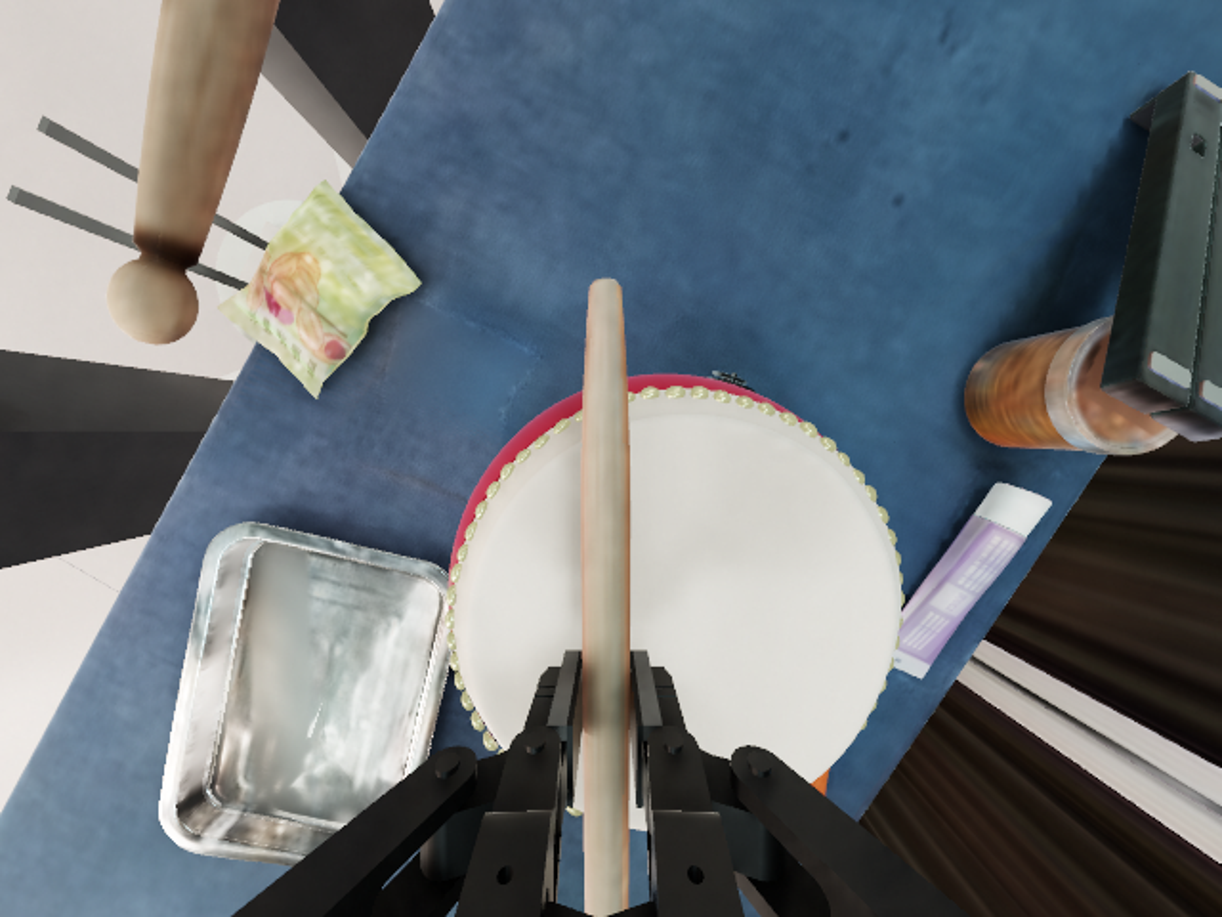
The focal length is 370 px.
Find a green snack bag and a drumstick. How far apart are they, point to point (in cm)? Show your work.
Green snack bag: pixel (316, 279), depth: about 23.6 cm
Drumstick: pixel (596, 717), depth: about 11.6 cm
Gap in the image plane: about 26.6 cm
Depth gap = 23.6 - 11.6 = 12.0 cm
Distance = sqrt(gap in the image plane^2 + depth gap^2) = sqrt(26.6^2 + 12.0^2) = 29.2 cm
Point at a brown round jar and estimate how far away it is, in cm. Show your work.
Location: (1014, 419)
Edges: (1022, 338), (1023, 446)
Size in pixels = sqrt((1023 - 1022)^2 + (446 - 338)^2) = 108 px
Physical size: about 7.4 cm
Depth = focal length * physical size / size in pixels = 370 * 7.4 / 108 = 25.4 cm
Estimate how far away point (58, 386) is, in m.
0.343
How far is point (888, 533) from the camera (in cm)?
17.0
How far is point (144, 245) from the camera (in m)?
0.078
